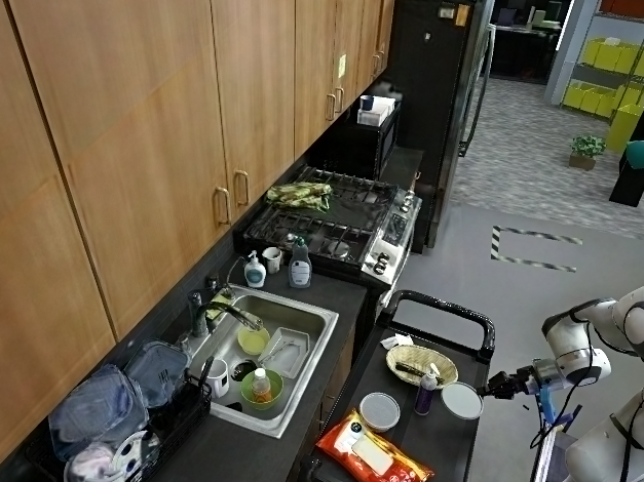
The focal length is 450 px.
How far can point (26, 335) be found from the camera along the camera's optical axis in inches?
26.70

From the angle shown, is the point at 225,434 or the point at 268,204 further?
the point at 268,204

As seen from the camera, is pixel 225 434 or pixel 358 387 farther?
pixel 358 387

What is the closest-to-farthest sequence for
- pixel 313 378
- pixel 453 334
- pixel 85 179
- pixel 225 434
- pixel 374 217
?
pixel 85 179
pixel 225 434
pixel 313 378
pixel 374 217
pixel 453 334

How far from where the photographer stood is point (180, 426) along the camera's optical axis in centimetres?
116.8

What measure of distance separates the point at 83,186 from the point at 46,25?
0.234 meters

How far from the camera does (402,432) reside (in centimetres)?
135.1

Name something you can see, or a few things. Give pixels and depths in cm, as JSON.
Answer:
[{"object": "cabinet door", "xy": [158, 201], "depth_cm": 90.8}, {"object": "orange wet wipes packet", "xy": [383, 463], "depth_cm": 122.2}, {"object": "round lid", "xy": [462, 408], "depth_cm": 127.4}, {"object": "service trolley", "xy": [310, 471], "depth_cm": 115.9}, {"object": "white cup", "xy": [270, 256], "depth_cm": 190.2}]

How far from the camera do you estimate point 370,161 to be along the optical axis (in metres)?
2.494

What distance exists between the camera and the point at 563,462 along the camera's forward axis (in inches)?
51.36

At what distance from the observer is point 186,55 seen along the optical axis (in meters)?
0.885

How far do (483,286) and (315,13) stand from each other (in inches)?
92.05

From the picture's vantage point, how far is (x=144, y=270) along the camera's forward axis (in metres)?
0.915

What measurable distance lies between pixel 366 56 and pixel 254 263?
1207 mm

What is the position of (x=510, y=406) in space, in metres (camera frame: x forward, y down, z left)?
(2.385, 0.886, -1.010)

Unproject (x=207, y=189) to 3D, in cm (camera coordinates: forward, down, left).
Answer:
(107.9, -12.5, 27.5)

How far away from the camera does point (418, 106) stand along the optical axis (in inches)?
111.12

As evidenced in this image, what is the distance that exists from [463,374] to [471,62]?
1863 millimetres
